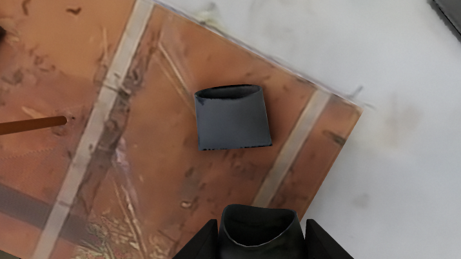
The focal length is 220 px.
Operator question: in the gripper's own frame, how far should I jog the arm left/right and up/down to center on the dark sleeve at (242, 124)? left: 10 mm, up: 42 mm
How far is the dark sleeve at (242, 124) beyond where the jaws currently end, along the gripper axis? 26 mm
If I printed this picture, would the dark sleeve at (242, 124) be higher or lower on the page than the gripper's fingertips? higher
